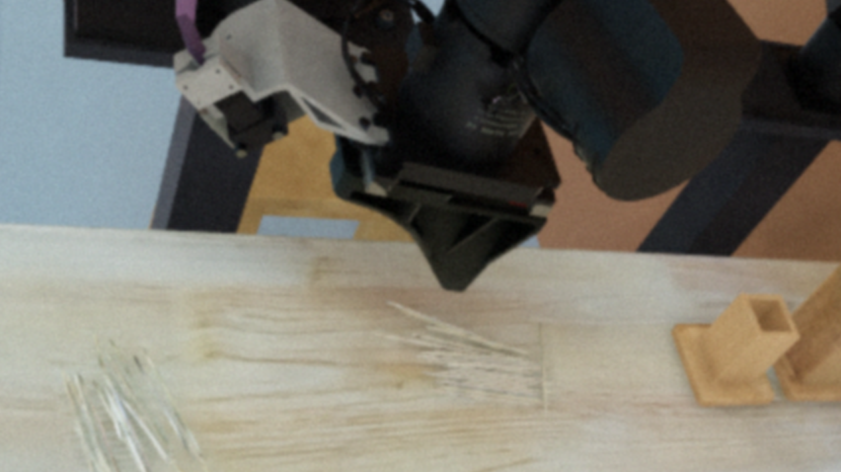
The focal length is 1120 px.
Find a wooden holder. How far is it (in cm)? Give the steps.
Location: (763, 334)
Opposite edges: (687, 373), (797, 332)
Size in pixels = √((797 - 687)² + (373 - 332)²) = 117 px
True size ≈ 7.1 cm
Depth = focal length × true size / size in pixels = 1120 × 7.1 / 117 = 68.0 cm
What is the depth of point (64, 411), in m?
0.523
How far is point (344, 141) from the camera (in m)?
0.469
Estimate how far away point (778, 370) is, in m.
0.708
